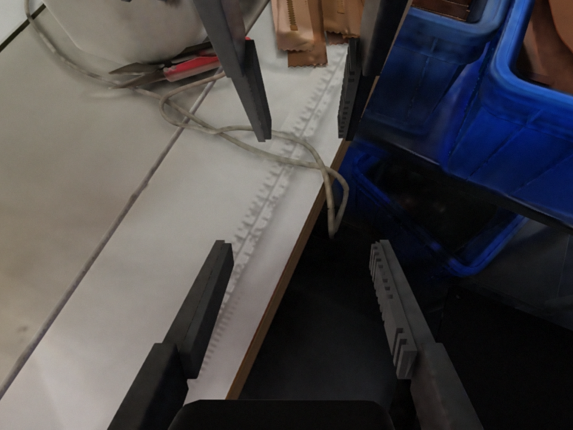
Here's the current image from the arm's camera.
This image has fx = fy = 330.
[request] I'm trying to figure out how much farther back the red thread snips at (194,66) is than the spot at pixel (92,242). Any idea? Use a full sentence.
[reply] The depth gap between the spot at pixel (92,242) and the farther red thread snips at (194,66) is 39 mm.
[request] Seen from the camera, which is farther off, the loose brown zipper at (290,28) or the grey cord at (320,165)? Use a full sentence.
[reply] Comparing the loose brown zipper at (290,28) with the grey cord at (320,165), the object at greater depth is the loose brown zipper.
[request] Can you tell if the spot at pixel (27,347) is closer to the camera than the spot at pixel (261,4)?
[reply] Yes.
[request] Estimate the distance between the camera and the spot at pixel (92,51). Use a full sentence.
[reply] Along the camera's viewing axis, the spot at pixel (92,51) is 275 mm out.
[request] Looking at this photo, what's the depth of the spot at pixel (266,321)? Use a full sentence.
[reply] The scene depth at the spot at pixel (266,321) is 202 mm.
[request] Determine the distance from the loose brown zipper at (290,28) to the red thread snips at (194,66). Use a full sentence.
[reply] The red thread snips at (194,66) lie at a distance from the loose brown zipper at (290,28) of about 83 mm.
